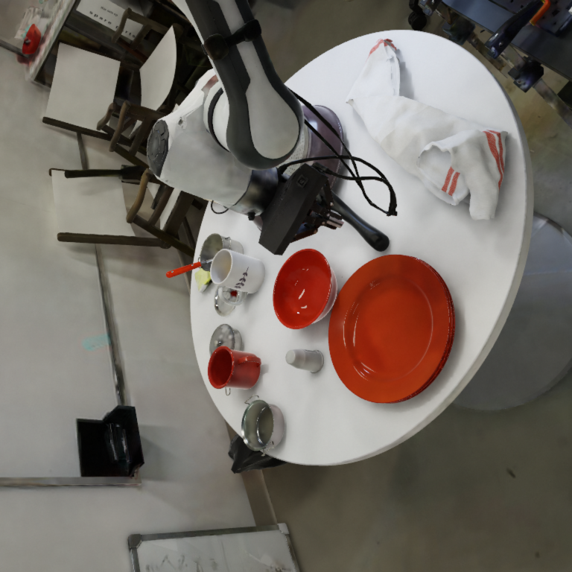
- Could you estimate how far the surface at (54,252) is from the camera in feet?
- 7.5 ft
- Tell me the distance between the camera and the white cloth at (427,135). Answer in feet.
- 3.2 ft
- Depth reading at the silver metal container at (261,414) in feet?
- 3.9 ft
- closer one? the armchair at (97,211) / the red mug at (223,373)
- the red mug
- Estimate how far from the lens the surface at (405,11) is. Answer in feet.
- 7.2 ft
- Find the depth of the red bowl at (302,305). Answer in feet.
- 3.8 ft
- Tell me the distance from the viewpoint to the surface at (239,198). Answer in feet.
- 2.6 ft
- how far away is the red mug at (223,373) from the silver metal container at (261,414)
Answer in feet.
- 0.4 ft
